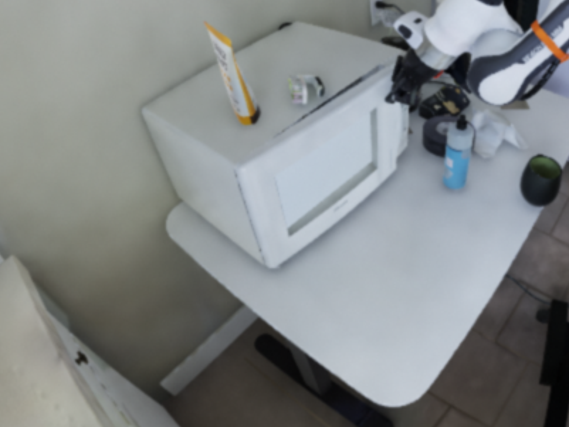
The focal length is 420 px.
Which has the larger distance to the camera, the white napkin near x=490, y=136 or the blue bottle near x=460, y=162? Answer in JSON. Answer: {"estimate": "white napkin"}
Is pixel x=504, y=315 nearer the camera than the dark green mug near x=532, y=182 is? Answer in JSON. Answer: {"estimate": false}
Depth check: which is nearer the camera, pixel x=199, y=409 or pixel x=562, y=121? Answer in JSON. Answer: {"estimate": "pixel x=562, y=121"}
